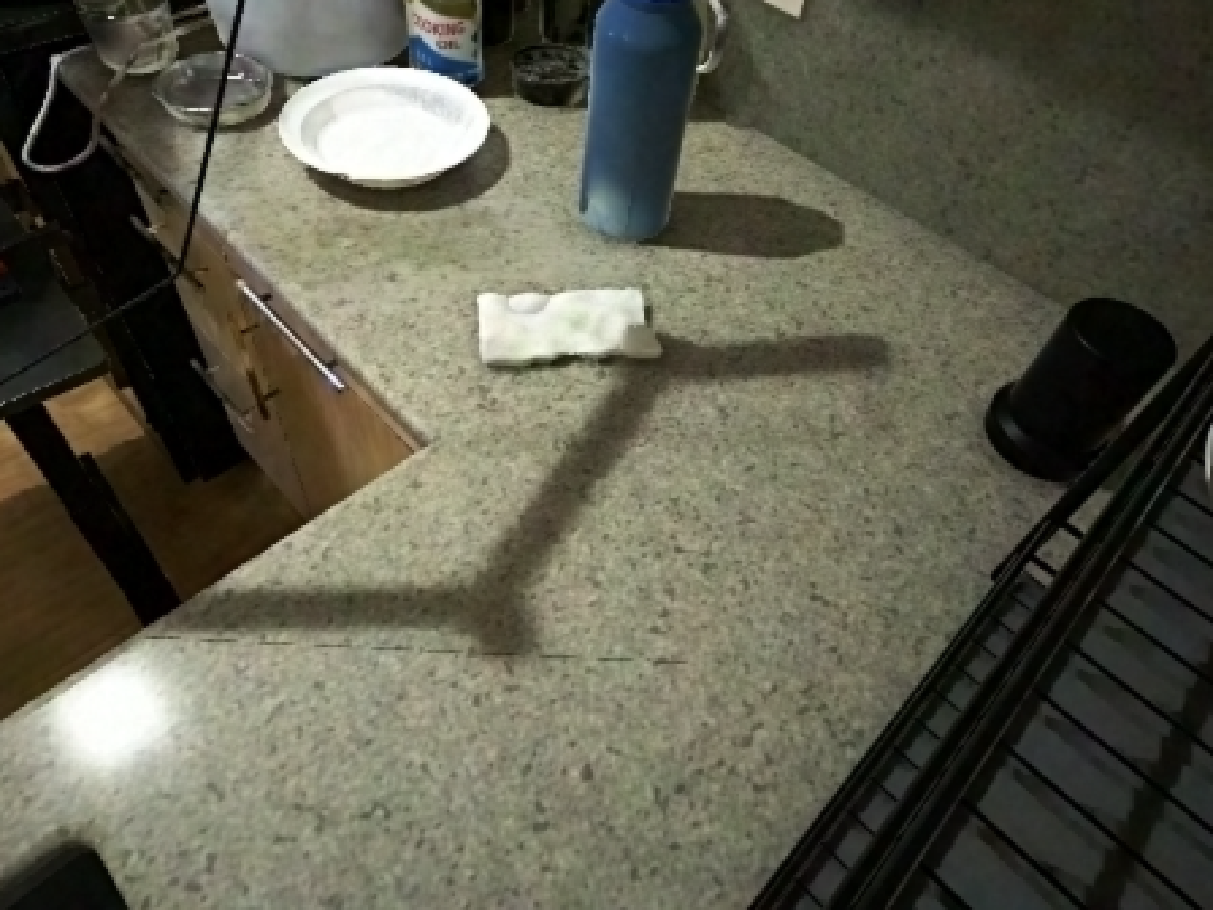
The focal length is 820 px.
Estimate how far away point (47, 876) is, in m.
0.485
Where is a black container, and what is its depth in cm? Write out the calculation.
Pixel: (1062, 394)
Opposite edges: (1011, 465), (1146, 311)
Apparent span = √((1146 − 1011)² + (465 − 311)²) = 205 px
Physical span ≈ 16.2 cm
Distance from the camera = focal length × physical span / apparent span = 820 × 16.2 / 205 = 64.8 cm
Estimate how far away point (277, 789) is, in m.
0.506
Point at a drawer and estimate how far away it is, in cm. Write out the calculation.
Pixel: (261, 448)
Opposite edges: (187, 314), (311, 510)
Apparent span = √((311 − 187)² + (510 − 314)²) = 232 px
Physical span ≈ 39.1 cm
Distance from the camera = focal length × physical span / apparent span = 820 × 39.1 / 232 = 138.2 cm
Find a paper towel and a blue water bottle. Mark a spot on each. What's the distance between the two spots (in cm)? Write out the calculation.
Paper towel: pixel (599, 312), depth ≈ 78.6 cm
Blue water bottle: pixel (637, 171), depth ≈ 81.3 cm
Offset in the image plane ≈ 14.7 cm
Depth offset = 81.3 − 78.6 = 2.7 cm
Total distance = √(offset in the image plane² + depth offset²) = √(14.7² + 2.7²) = 14.9 cm
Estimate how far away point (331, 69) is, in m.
1.018
